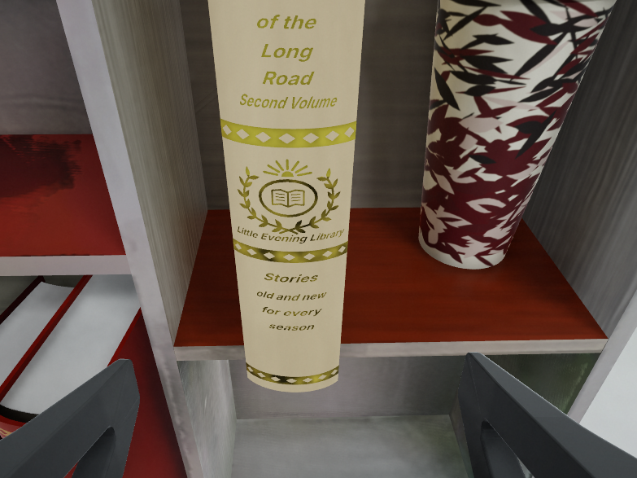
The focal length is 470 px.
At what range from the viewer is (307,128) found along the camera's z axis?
154 millimetres

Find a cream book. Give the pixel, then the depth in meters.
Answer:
(296, 69), 0.143 meters

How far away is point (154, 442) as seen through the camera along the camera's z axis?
1.060ft

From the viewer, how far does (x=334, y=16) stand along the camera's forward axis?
0.447 feet

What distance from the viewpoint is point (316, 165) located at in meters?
0.163

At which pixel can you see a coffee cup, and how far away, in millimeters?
(525,58), 227 millimeters

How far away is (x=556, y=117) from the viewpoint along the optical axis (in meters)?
0.254

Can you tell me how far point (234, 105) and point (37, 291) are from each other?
1.023 feet

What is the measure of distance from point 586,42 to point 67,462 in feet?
0.856

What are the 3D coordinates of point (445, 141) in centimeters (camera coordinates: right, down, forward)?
(7.3, -5.6, 27.4)

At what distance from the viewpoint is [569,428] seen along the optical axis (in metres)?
0.077

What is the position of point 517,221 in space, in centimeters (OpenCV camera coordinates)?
(12.4, -1.1, 30.2)

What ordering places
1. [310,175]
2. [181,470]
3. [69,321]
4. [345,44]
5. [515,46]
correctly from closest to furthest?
[345,44]
[310,175]
[515,46]
[69,321]
[181,470]

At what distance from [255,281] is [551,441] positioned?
0.138m

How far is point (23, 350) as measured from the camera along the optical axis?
0.328 meters

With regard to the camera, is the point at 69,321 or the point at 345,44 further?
the point at 69,321

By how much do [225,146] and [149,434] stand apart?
0.761ft

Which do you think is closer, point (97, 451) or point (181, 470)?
point (97, 451)

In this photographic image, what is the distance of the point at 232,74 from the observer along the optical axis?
0.484 feet
